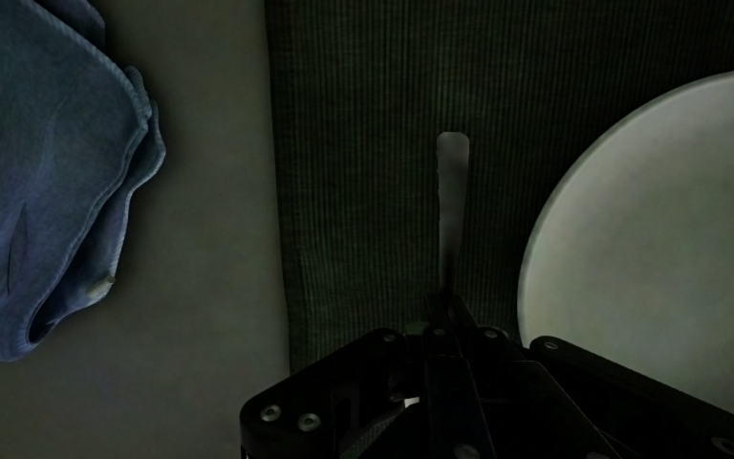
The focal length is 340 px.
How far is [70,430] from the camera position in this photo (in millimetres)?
214

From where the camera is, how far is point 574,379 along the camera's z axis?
116mm

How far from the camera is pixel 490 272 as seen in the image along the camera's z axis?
19.1 centimetres

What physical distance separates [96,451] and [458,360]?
255mm

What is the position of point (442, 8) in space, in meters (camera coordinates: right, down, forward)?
(0.036, -0.104, 0.161)

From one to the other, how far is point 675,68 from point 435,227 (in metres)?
0.139

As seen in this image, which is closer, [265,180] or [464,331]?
[464,331]

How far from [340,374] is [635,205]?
17.1cm

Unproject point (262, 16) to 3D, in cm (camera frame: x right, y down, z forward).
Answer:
(-5.0, -10.2, 16.4)

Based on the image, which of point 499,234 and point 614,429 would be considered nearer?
point 614,429

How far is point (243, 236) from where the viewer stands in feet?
0.616

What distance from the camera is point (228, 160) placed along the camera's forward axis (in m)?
0.178

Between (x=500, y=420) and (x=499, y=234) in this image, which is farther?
(x=499, y=234)

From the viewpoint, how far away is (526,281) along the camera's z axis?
16.4 cm

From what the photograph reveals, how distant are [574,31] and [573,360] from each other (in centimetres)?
15.0

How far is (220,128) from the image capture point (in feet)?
0.574

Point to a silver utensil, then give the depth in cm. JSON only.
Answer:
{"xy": [458, 148], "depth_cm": 15.4}

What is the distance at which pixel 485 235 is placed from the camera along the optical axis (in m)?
0.186
